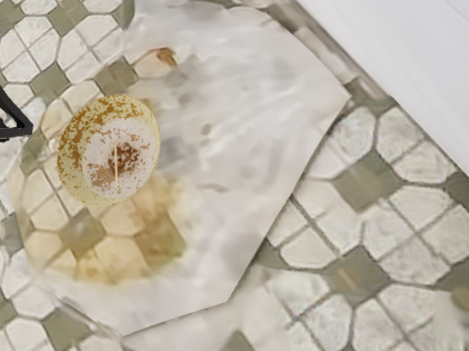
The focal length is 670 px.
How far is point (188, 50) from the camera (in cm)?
69.2
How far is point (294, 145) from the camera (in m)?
0.619
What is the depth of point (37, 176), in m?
0.725
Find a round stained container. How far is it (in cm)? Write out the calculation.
Position in the image: (90, 179)
Endpoints: (108, 96), (108, 206)
Apparent size = 206 - 96 = 110 px
Actual size: about 11.3 cm
Depth = focal length * actual size / apparent size = 670 * 11.3 / 110 = 68.8 cm
